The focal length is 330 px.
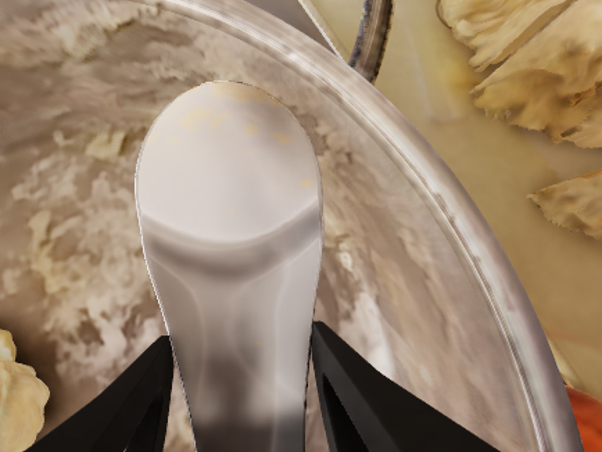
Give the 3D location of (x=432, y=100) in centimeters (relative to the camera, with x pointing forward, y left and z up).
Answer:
(22.3, -8.0, 8.1)

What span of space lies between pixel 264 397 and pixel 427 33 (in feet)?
0.79

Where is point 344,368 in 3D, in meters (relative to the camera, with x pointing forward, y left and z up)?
(0.079, -0.008, -0.031)

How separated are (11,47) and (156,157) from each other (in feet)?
0.32

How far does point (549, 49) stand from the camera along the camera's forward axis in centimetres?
18.8

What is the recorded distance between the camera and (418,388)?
0.15 m

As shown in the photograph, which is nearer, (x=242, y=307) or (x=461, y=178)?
(x=242, y=307)

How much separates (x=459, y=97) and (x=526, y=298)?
16.7cm

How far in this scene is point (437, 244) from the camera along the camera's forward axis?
11.5cm

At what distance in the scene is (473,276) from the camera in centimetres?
10.4

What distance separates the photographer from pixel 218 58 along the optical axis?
12.5cm

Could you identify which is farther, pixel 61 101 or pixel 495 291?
pixel 61 101

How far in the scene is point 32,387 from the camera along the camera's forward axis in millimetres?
140

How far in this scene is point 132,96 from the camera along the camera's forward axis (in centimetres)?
16.7

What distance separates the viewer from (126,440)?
0.07 metres

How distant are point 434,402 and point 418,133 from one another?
10.2 cm

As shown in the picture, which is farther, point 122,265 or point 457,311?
point 122,265

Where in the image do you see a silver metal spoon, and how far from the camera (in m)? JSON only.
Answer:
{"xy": [203, 237], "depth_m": 0.112}
